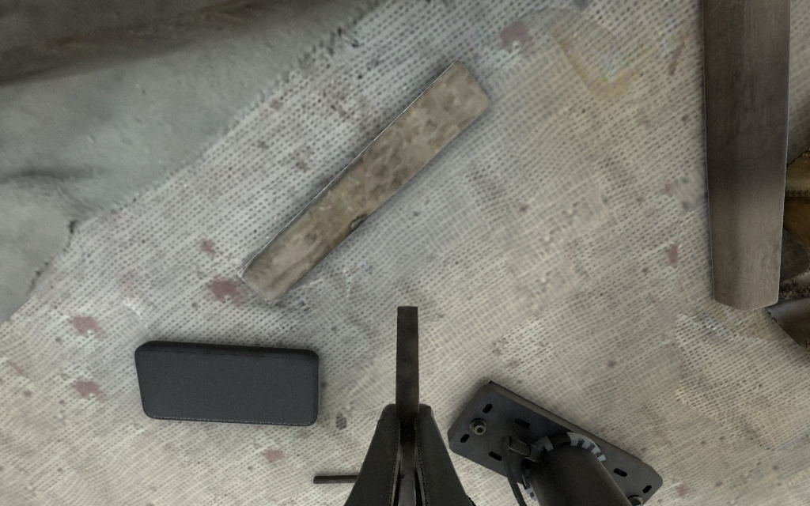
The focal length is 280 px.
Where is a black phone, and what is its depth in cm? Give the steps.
Location: (250, 371)
Edge pixels: (137, 379), (320, 388)
Size in the image = √((320 - 137)² + (388 - 379)²) = 183 px
Actual size ≈ 15.1 cm
Depth = focal length · actual size / size in the image = 280 · 15.1 / 183 = 23.1 cm
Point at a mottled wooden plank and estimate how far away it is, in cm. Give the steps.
Location: (370, 175)
Edge pixels: (254, 291), (475, 80)
Size in the image = √((475 - 254)² + (291 - 80)²) = 306 px
Actual size ≈ 21.8 cm
Depth = focal length · actual size / size in the image = 280 · 21.8 / 306 = 19.9 cm
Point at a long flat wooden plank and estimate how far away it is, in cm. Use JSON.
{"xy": [762, 45], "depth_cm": 16.9}
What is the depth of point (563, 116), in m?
0.200
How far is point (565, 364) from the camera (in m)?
0.246
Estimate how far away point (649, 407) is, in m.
0.258
